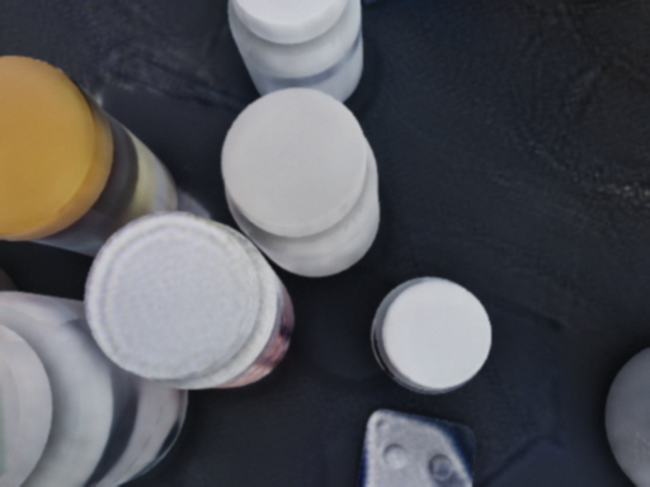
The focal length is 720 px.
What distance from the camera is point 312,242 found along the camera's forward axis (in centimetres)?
18.4

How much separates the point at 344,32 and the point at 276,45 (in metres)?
0.02

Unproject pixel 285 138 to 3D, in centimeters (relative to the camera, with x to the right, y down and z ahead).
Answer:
(-0.9, -2.5, 17.1)

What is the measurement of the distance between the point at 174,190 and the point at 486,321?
10.7cm

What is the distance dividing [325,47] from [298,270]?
66mm

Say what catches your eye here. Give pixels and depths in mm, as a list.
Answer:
- plain pill bottle (330, 197): 169 mm

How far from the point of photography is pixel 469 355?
0.18m

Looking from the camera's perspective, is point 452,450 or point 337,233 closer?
point 337,233

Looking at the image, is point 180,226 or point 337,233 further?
point 337,233

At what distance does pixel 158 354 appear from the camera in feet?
0.51

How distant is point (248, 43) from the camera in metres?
0.20

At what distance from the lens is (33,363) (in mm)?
144

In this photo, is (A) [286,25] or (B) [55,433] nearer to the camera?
(B) [55,433]

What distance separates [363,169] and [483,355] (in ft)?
0.18

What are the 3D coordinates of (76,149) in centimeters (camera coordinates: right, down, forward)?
(-5.3, -2.0, 15.5)

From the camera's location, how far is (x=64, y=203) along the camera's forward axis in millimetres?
154

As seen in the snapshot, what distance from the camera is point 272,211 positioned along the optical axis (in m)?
0.17

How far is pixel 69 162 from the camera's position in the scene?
0.508ft
